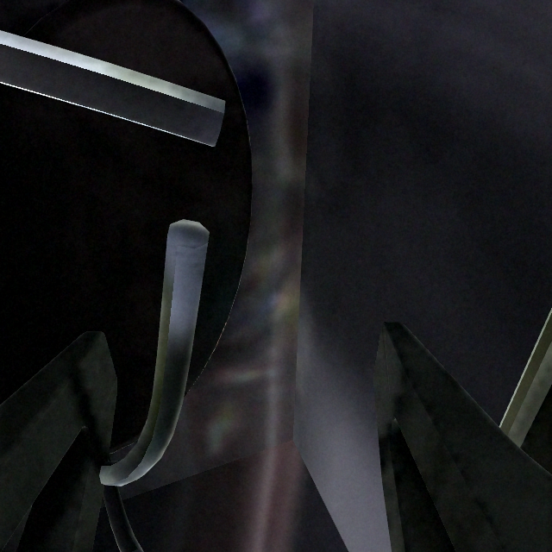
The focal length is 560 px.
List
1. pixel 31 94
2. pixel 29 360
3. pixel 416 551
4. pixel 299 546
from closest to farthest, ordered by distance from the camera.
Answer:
pixel 416 551 < pixel 31 94 < pixel 29 360 < pixel 299 546

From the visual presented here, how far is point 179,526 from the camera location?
0.225 metres

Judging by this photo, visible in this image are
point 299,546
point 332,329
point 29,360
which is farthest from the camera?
point 299,546

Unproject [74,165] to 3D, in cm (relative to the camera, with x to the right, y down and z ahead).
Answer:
(-3.8, -2.1, 10.7)

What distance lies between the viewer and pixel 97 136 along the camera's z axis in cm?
10.6

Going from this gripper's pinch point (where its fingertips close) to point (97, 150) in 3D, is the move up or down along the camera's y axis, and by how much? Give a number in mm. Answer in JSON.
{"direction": "up", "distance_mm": 37}

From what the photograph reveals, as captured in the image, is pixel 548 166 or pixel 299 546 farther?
pixel 299 546

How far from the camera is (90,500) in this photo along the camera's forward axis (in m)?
0.086

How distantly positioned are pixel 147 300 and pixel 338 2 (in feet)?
0.259

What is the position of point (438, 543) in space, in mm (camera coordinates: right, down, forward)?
(22, 36, 76)

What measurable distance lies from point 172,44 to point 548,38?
63 mm

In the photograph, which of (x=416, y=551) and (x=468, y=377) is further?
(x=468, y=377)

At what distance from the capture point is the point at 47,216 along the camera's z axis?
110 mm

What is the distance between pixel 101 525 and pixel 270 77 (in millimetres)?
184

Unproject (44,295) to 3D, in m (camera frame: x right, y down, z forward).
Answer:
(-0.048, 0.004, 0.117)

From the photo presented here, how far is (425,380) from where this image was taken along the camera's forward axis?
7.0 cm

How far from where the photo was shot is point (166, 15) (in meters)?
0.101

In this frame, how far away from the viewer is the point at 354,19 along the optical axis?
0.122m

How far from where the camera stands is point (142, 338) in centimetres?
12.8

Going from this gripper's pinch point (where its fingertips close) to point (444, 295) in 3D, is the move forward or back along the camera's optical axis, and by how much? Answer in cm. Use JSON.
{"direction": "forward", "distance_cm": 2.0}

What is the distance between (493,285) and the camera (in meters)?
0.100

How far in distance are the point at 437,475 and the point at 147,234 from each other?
0.078m

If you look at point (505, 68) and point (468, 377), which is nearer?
point (505, 68)

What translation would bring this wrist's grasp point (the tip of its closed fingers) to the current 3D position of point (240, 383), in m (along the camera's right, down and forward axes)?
(-0.008, 0.028, 0.121)

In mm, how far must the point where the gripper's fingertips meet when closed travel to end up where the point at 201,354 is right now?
42

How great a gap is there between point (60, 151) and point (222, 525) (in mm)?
173
